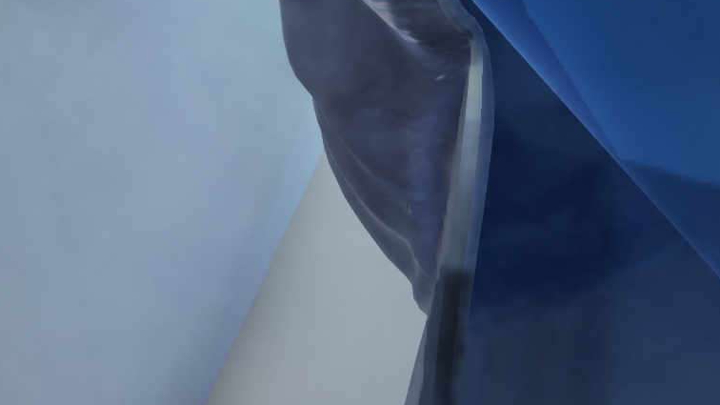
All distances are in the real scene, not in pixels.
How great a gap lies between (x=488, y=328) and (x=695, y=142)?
0.086 meters

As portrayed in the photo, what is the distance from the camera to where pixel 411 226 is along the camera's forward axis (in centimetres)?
10.2

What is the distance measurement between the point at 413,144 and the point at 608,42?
22mm

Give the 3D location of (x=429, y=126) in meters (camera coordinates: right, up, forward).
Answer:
(0.007, 0.007, 0.085)

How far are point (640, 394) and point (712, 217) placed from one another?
10.7 cm

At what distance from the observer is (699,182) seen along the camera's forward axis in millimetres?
92

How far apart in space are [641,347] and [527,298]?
1.42 inches

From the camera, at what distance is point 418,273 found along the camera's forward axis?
11.8cm

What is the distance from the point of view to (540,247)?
18.2cm

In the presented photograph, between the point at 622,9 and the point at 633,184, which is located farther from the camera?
the point at 633,184

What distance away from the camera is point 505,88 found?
180 mm

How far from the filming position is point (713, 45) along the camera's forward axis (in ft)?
0.232

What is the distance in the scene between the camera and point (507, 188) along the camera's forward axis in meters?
0.181

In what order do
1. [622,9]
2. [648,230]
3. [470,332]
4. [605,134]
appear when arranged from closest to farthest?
1. [622,9]
2. [605,134]
3. [470,332]
4. [648,230]

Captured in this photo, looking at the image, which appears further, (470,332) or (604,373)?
(604,373)

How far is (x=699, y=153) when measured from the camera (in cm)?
8.6

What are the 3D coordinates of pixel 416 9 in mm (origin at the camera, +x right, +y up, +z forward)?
(5, 15, 69)

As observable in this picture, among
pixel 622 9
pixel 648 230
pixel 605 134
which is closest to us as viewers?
pixel 622 9

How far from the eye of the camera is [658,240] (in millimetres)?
190

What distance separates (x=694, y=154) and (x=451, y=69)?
28 millimetres

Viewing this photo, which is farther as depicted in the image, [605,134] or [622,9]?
[605,134]

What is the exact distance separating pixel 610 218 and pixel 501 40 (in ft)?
0.153

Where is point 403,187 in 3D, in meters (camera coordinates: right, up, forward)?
(0.005, 0.002, 0.095)
